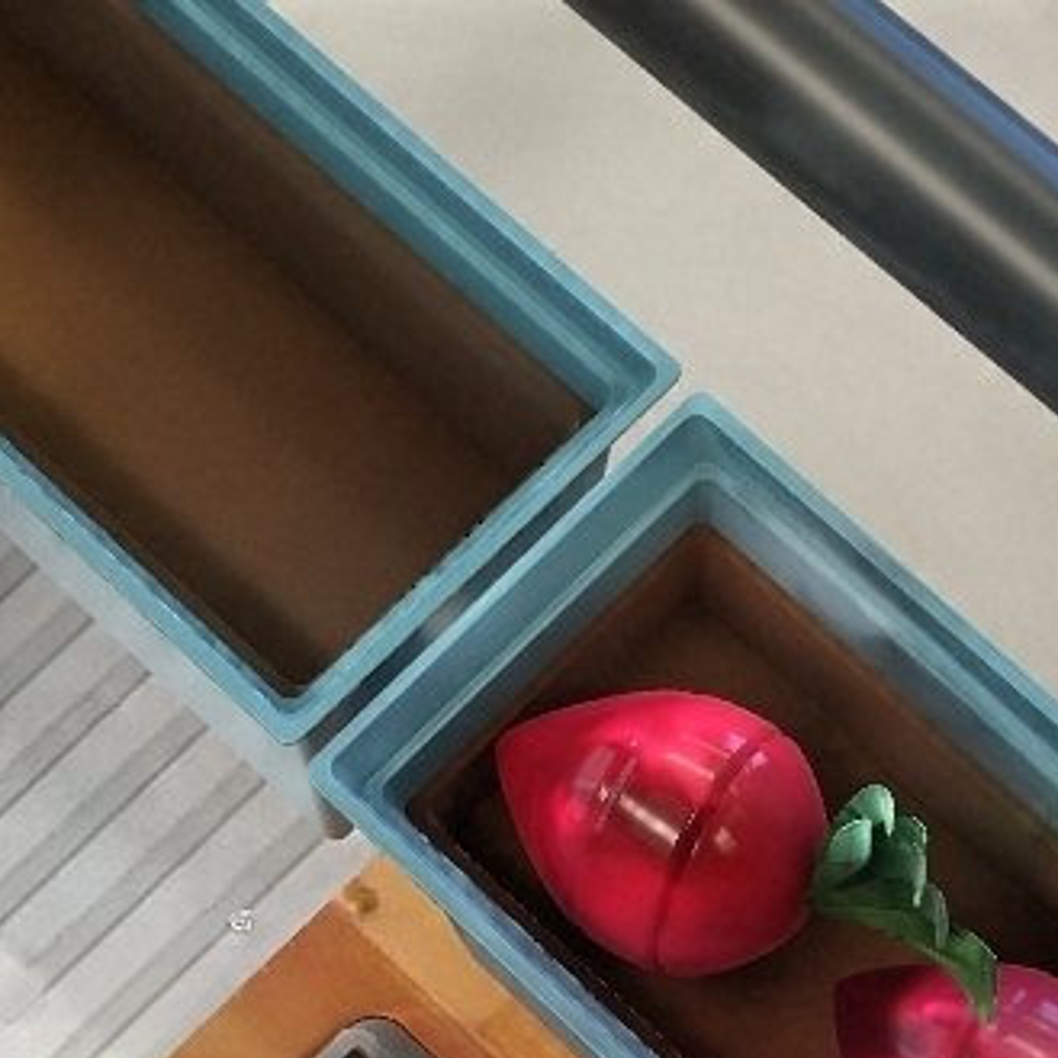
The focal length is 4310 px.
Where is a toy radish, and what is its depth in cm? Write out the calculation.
Position in the image: (664, 831)
Edge pixels: (731, 967), (771, 724)
Size in pixels = √((771 - 731)² + (967 - 724)²) = 246 px
Physical size ≈ 4.4 cm
Distance from the camera = focal length · physical size / size in pixels = 4310 · 4.4 / 246 = 77.1 cm
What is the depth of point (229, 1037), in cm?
92.1
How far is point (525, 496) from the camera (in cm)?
78.9
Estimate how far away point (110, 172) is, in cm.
87.5
